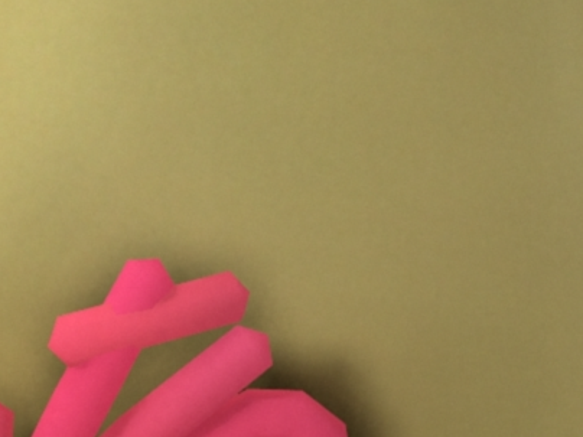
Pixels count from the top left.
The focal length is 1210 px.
What depth does the camera see the spot at pixel [225, 359] at (centimeters)? 10.3 centimeters
Depth of the spot at pixel [65, 384] from the viewer (centimeters)? 10.2 centimeters
Quick one: depth of the spot at pixel [222, 352] (centimeters)? 10.4 centimeters
How far is the spot at pixel [126, 421] from me, looking through this camera (centimeters)? 10.5 centimeters
Length of the straight line joining the spot at pixel [234, 400] and the spot at pixel [65, 384] (centimeters)? 1.6 centimeters
So how far away from us is the spot at pixel [321, 421] in this picture (centimeters)? 10.6 centimeters
